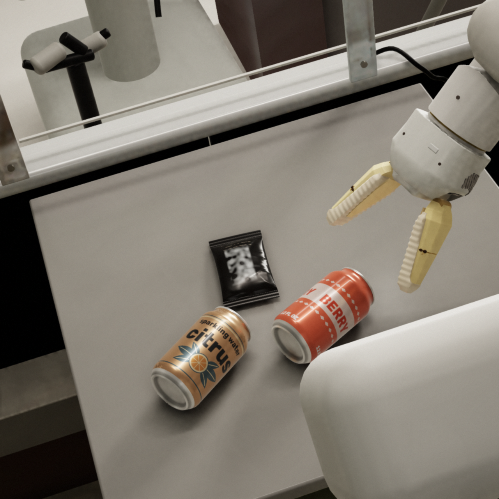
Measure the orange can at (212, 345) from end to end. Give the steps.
Actual span ≈ 12.8 cm
Opposite edges: (162, 399), (240, 316)
Span in the image = √((240 − 162)² + (399 − 316)²) = 114 px
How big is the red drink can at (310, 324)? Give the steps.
Actual span ≈ 12.7 cm
Opposite edges: (280, 350), (366, 279)
Span in the image = √((366 − 280)² + (350 − 279)²) = 112 px
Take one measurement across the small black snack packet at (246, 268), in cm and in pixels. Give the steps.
Actual span ≈ 6.4 cm
Opposite edges: (218, 275), (268, 263)
Span in the image = √((268 − 218)² + (275 − 263)²) = 51 px
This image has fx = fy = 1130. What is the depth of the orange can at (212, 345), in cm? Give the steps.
Depth = focal length × actual span / span in the image = 1130 × 12.8 / 114 = 126.9 cm
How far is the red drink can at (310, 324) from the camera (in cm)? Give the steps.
Depth = focal length × actual span / span in the image = 1130 × 12.7 / 112 = 128.1 cm
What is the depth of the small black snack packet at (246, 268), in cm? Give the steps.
Depth = focal length × actual span / span in the image = 1130 × 6.4 / 51 = 141.8 cm
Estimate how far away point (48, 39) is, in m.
2.927
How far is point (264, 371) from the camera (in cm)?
128.8
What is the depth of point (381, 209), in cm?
145.5
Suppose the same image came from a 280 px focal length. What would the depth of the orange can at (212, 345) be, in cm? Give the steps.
Depth = focal length × actual span / span in the image = 280 × 12.8 / 114 = 31.4 cm
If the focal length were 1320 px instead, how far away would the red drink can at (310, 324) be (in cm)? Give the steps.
Depth = focal length × actual span / span in the image = 1320 × 12.7 / 112 = 149.7 cm
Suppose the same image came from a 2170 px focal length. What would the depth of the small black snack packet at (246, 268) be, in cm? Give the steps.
Depth = focal length × actual span / span in the image = 2170 × 6.4 / 51 = 272.3 cm
